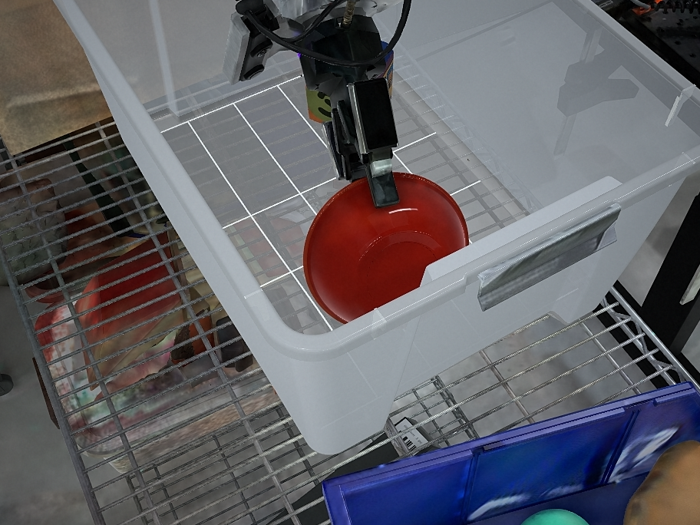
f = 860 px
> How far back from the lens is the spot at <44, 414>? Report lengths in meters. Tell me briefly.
Roughly 1.57 metres from the viewpoint.
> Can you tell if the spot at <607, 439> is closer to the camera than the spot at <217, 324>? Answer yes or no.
Yes.
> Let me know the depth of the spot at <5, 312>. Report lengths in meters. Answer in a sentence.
The camera is 1.70 metres from the spot at <5, 312>.
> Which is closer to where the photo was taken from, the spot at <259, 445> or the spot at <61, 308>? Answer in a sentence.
It's the spot at <259, 445>.
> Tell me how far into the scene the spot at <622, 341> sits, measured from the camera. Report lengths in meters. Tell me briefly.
Around 1.59 metres.
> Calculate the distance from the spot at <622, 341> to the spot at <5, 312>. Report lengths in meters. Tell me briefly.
Looks like 1.19 metres.
